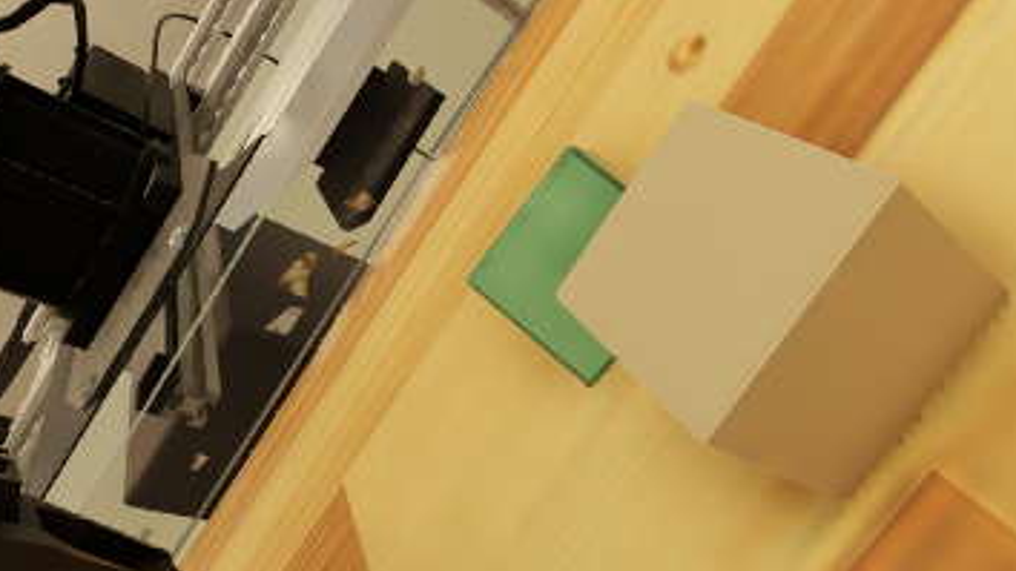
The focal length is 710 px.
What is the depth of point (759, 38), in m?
0.121
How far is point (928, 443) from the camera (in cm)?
7.7
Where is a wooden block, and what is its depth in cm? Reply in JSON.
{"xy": [776, 276], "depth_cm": 6.6}
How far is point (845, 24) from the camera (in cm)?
10.8
